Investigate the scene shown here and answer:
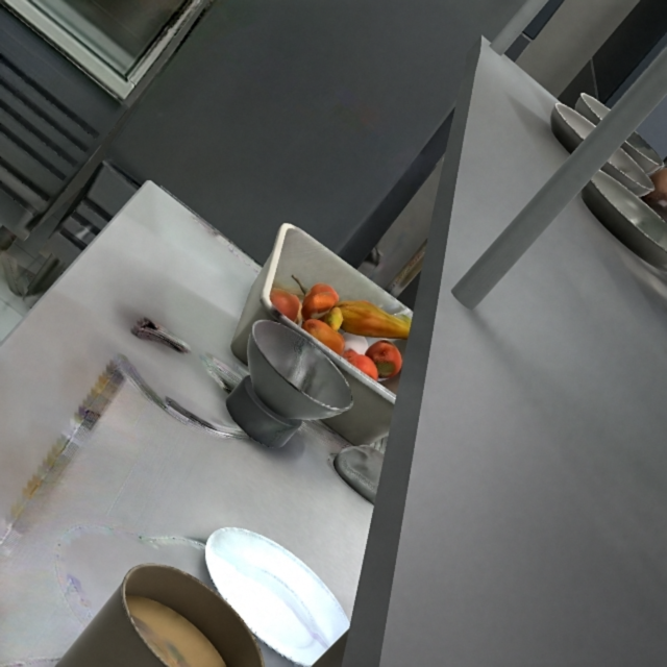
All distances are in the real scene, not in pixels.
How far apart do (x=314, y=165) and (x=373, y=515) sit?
9.306 ft

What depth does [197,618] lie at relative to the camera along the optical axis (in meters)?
1.475

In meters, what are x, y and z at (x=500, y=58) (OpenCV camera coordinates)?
(0.232, -0.382, 2.353)

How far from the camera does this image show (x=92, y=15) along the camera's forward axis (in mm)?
3767

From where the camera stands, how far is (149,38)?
12.367 ft

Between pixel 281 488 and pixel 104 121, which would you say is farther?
pixel 104 121

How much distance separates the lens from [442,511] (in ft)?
3.033

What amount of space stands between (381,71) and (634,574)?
2.691 meters

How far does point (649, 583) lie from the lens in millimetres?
1069

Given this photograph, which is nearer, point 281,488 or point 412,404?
point 412,404

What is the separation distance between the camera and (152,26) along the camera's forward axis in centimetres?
376.1

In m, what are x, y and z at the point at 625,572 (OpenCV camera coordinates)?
(0.182, 0.149, 1.053)

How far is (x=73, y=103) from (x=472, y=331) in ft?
8.947

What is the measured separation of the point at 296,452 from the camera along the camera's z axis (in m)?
2.109

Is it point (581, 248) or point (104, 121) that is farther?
point (104, 121)

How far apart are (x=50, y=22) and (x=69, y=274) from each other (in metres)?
1.833

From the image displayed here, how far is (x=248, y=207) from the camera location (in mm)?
3792
